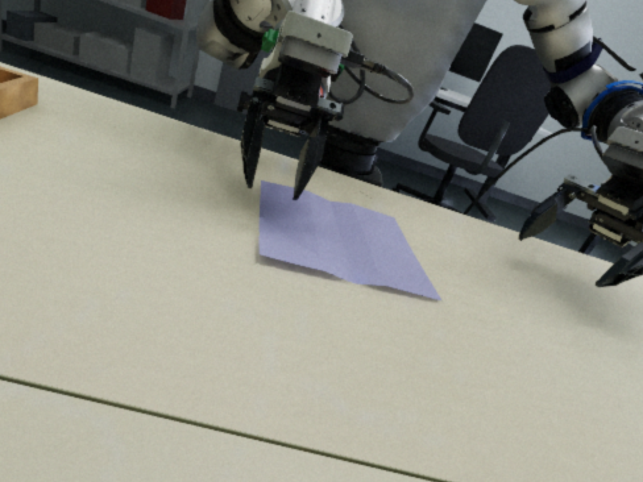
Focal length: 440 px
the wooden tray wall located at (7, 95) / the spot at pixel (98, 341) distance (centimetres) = 28.4
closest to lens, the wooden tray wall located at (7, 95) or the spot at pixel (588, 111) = wooden tray wall located at (7, 95)
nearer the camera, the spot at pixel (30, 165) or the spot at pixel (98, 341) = spot at pixel (98, 341)
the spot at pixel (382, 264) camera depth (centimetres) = 36.0
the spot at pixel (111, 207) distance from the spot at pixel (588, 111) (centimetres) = 55.2
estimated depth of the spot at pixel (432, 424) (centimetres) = 22.7
